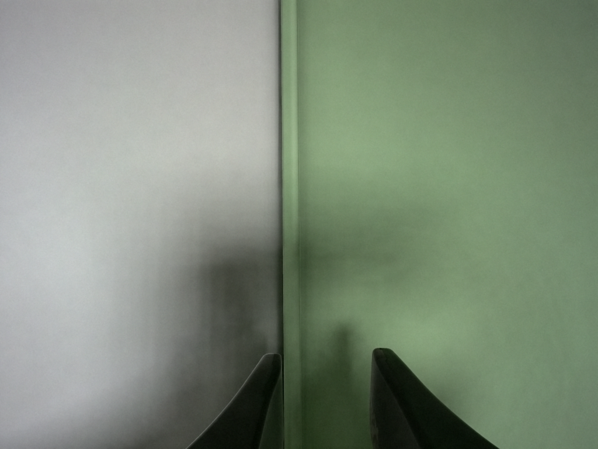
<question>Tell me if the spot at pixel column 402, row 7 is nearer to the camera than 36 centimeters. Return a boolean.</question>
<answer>True</answer>
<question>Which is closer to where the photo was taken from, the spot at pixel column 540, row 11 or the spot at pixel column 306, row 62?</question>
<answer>Looking at the spot at pixel column 540, row 11 and the spot at pixel column 306, row 62, the camera sits closer to the spot at pixel column 306, row 62.</answer>
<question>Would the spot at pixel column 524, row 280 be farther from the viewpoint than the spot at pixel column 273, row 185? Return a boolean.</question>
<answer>True</answer>
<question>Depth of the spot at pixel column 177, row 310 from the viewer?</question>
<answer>Along the camera's viewing axis, the spot at pixel column 177, row 310 is 12.7 centimeters out.</answer>
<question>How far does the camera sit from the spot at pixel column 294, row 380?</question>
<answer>From where the picture was taken, the spot at pixel column 294, row 380 is about 12.6 centimeters away.</answer>
